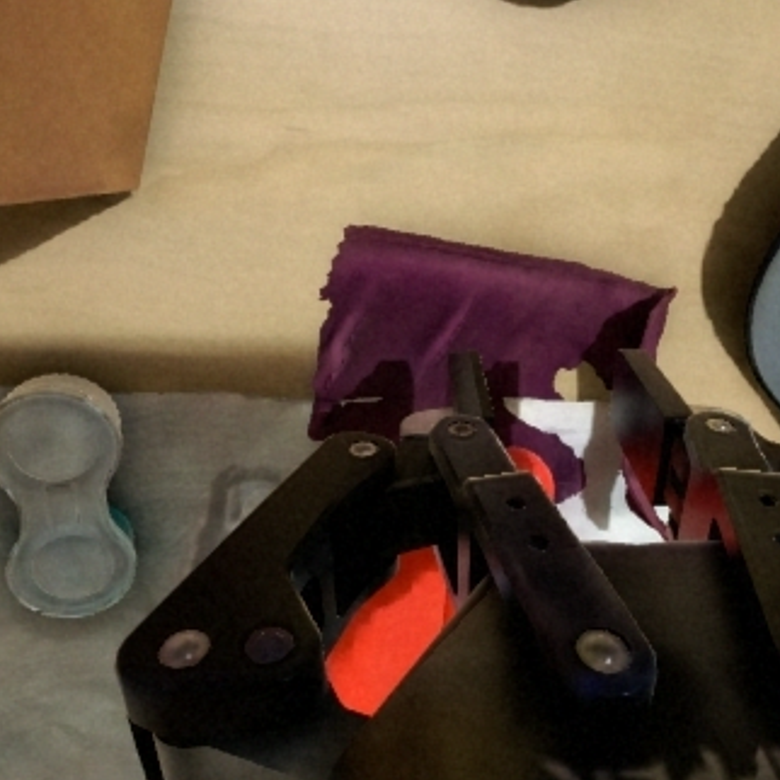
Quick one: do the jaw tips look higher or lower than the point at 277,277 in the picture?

lower

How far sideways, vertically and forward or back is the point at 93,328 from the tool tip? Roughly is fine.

11 centimeters to the left, then 1 centimeter up, then 1 centimeter forward

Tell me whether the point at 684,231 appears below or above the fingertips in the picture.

above

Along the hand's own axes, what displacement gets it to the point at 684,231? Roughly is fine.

6 centimeters to the right, then 3 centimeters up, then 6 centimeters forward

